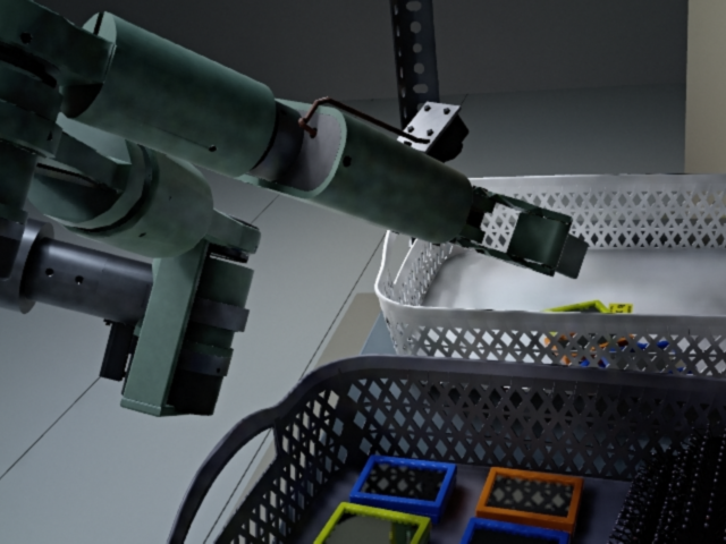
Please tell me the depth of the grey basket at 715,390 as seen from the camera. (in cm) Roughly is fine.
About 49 centimeters
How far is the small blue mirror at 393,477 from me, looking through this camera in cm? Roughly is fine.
About 53 centimeters
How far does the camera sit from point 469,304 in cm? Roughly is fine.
About 75 centimeters
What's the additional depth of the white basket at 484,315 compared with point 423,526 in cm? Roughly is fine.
About 11 centimeters
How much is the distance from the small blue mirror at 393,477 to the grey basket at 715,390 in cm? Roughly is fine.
About 18 centimeters
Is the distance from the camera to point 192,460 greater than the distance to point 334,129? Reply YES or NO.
YES
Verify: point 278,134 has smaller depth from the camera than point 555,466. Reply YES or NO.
YES
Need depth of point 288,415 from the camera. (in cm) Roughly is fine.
About 52 centimeters
